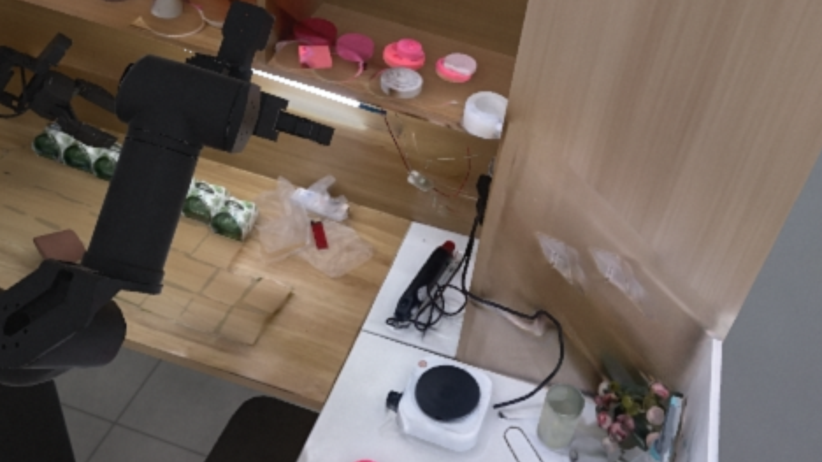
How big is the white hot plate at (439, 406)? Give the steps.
True span ≈ 15.8 cm
Edges: (390, 390), (482, 421)
Span in the image = sqrt((482 - 390)^2 + (421 - 390)^2) = 97 px
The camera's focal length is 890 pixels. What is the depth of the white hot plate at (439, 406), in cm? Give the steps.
Depth = focal length * true span / span in the image = 890 * 15.8 / 97 = 145.0 cm
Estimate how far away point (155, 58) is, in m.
0.90
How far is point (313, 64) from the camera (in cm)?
139.6
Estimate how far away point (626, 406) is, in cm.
140.1
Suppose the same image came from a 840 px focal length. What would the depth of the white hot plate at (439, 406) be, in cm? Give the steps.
Depth = focal length * true span / span in the image = 840 * 15.8 / 97 = 136.8 cm
